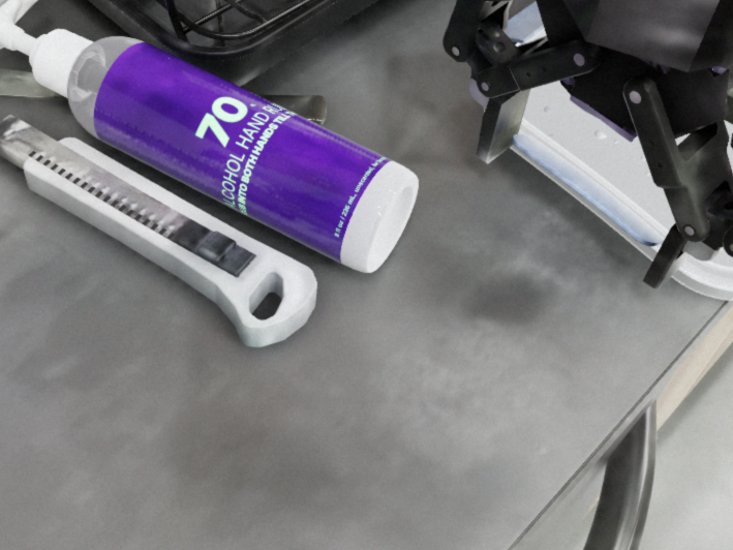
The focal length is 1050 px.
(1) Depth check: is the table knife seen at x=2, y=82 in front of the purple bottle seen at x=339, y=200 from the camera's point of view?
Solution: no
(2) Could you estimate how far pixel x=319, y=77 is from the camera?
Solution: roughly 512 mm
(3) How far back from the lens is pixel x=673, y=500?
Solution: roughly 1349 mm
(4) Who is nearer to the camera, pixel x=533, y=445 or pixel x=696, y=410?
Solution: pixel x=533, y=445
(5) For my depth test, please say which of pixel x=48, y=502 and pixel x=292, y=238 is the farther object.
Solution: pixel x=292, y=238
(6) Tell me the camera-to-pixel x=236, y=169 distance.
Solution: roughly 424 mm
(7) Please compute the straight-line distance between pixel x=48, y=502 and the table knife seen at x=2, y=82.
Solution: roughly 215 mm
